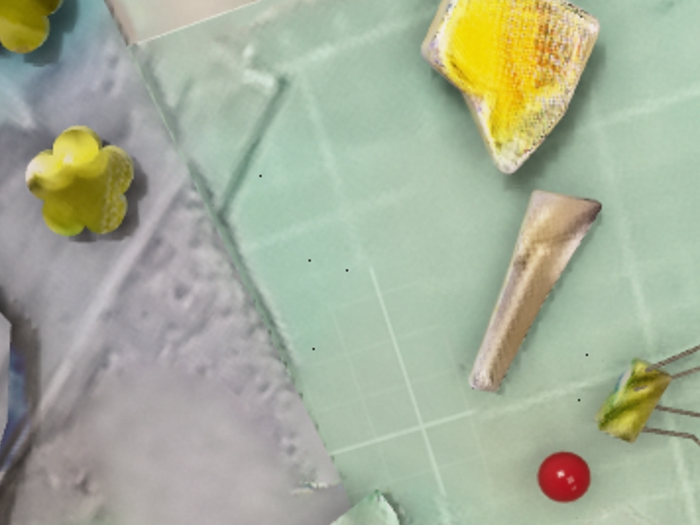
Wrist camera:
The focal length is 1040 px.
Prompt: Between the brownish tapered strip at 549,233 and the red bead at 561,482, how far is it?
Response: Roughly 2.0 inches.

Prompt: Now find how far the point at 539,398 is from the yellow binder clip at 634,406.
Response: I get 0.7 inches.

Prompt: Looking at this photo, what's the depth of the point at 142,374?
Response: I'd say 8.2 inches.

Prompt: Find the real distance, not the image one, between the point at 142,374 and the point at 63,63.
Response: Around 2.5 inches.

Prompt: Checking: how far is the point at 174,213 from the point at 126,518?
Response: Looks like 2.6 inches.

